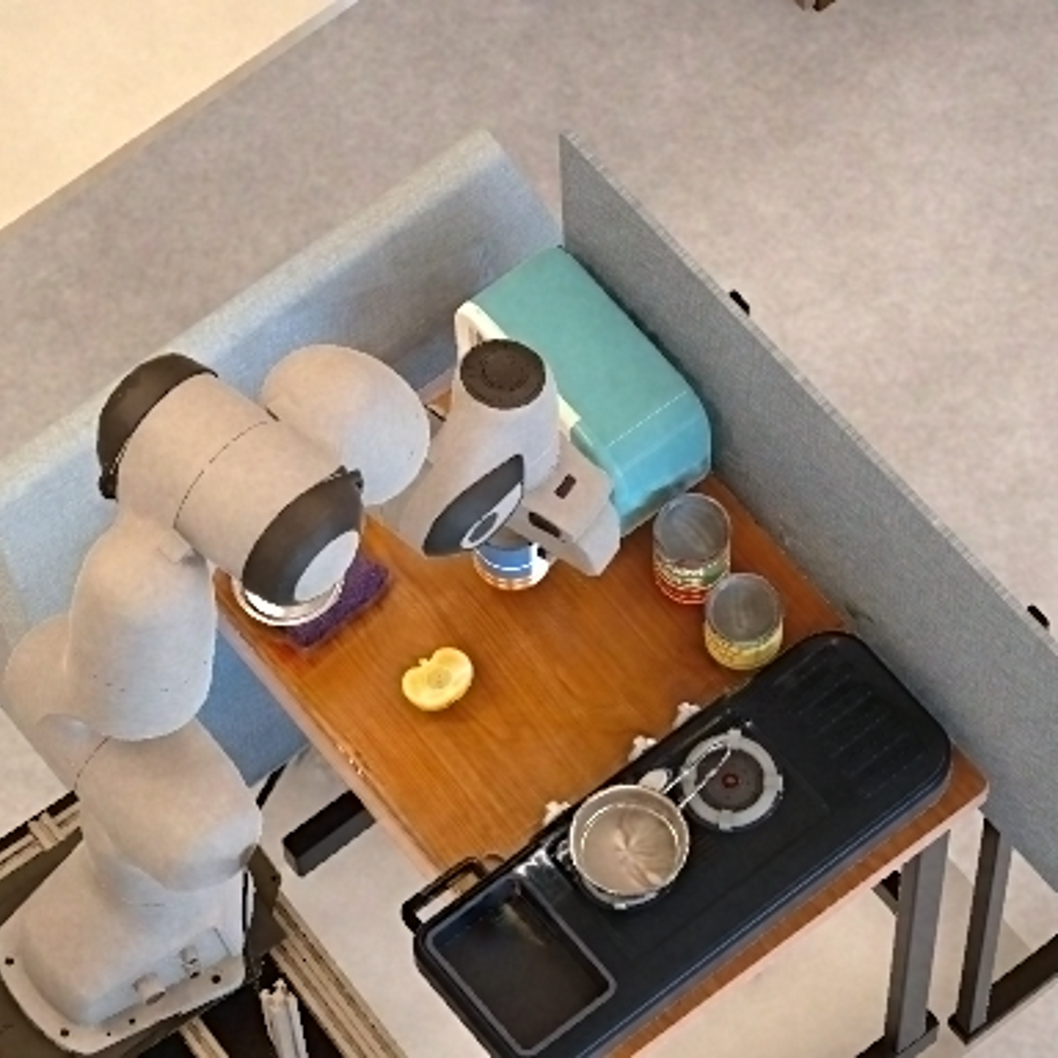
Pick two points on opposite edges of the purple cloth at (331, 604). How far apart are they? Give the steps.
Physical size ≈ 9.9 cm
Edge pixels: (292, 641), (375, 564)
Size in pixels = √((375 − 292)² + (641 − 564)²) = 113 px
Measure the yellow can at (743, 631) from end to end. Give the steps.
Physical size ≈ 8.2 cm
Edge pixels: (743, 573), (743, 669)
Size in pixels = 669 − 573 = 96 px
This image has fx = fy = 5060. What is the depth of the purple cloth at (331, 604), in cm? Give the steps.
Depth = focal length × physical size / size in pixels = 5060 × 9.9 / 113 = 443.3 cm
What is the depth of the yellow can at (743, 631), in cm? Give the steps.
Depth = focal length × physical size / size in pixels = 5060 × 8.2 / 96 = 432.2 cm
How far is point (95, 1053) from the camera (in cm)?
419.1
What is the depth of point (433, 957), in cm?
418.1
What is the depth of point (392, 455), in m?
3.779
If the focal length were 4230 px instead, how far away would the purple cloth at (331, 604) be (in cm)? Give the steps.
Depth = focal length × physical size / size in pixels = 4230 × 9.9 / 113 = 370.6 cm
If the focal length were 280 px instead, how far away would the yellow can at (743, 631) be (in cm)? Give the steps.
Depth = focal length × physical size / size in pixels = 280 × 8.2 / 96 = 23.9 cm
